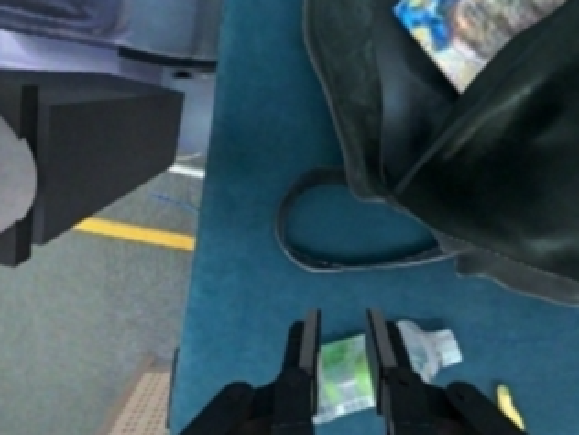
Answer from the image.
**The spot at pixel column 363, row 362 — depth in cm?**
About 34.7 cm

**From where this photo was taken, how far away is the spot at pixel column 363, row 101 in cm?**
About 23.6 cm

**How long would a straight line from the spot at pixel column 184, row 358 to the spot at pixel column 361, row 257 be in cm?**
About 22.5 cm

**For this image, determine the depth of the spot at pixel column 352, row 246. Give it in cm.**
About 35.0 cm

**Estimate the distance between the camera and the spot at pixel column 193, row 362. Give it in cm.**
About 41.7 cm

